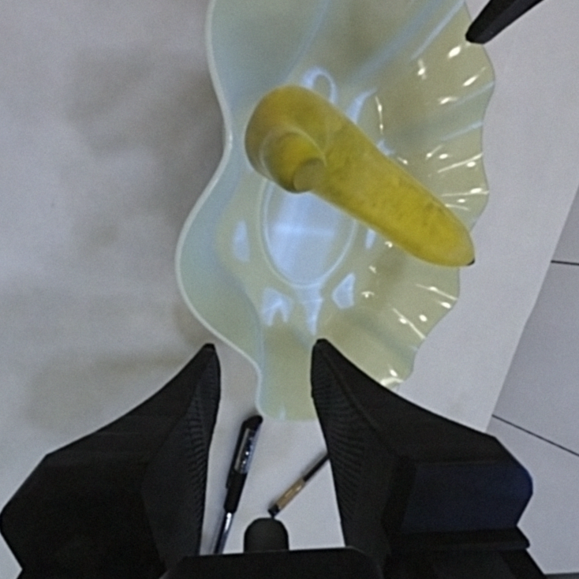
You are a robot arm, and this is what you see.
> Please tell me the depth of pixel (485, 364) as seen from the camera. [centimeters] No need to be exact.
59 centimetres
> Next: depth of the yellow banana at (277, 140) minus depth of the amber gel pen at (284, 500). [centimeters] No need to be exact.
-15 centimetres
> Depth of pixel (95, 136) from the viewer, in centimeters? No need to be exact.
10 centimetres
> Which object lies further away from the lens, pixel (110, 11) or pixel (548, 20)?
Pixel (548, 20)
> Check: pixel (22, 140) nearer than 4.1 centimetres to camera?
No
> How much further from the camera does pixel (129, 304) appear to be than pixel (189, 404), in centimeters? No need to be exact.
5 centimetres
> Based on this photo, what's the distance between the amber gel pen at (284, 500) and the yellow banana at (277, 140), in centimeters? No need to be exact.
26 centimetres
